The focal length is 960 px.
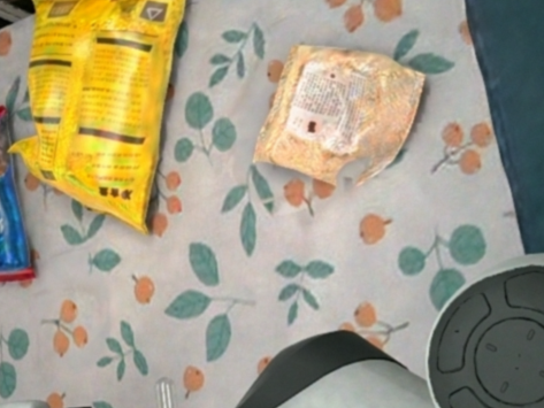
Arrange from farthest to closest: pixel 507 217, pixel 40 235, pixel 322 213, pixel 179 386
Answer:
1. pixel 40 235
2. pixel 179 386
3. pixel 322 213
4. pixel 507 217

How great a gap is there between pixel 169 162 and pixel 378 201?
220 millimetres

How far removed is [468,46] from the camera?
0.763 meters

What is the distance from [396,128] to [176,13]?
0.248 m

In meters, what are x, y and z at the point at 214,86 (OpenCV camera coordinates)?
(-0.053, -0.109, 0.886)

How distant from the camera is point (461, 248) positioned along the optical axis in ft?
2.459

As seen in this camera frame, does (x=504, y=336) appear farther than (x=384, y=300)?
No

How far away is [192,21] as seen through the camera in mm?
900

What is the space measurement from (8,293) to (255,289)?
0.301m

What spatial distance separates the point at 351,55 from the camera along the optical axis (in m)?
0.786

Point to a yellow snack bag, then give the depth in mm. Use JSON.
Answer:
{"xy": [78, 61], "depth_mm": 892}

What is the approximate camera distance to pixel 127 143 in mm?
876

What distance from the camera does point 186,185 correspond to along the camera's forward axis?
888 mm

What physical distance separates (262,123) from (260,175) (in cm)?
4.7

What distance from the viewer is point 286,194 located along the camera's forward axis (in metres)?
0.832

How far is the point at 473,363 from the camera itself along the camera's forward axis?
0.356 metres

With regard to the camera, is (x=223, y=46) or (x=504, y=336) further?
(x=223, y=46)

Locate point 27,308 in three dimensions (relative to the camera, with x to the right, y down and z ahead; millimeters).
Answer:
(-251, 107, 973)
